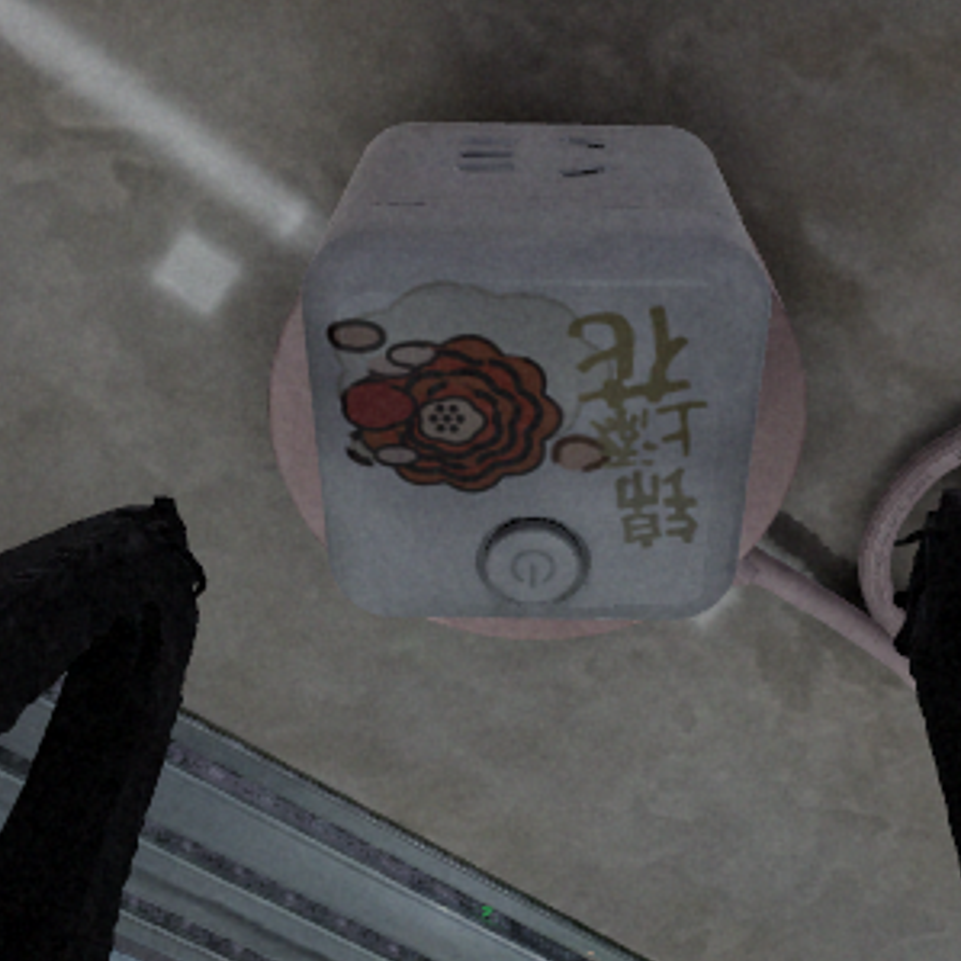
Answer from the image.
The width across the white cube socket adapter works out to 2.2 inches.
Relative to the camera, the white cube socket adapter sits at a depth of 5.1 inches.
